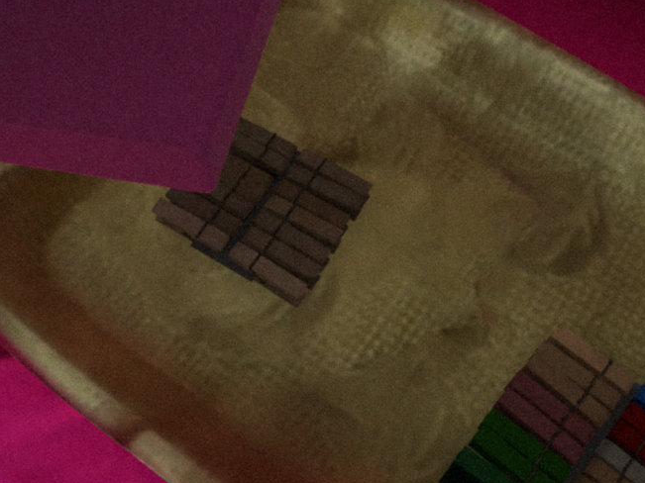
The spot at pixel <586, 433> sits 12 inches from the camera.
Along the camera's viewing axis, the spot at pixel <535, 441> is 11 inches out.
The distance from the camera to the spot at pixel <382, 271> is 13 inches.
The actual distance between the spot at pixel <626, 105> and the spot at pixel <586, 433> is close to 5 inches.
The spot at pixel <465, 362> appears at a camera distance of 12 inches.
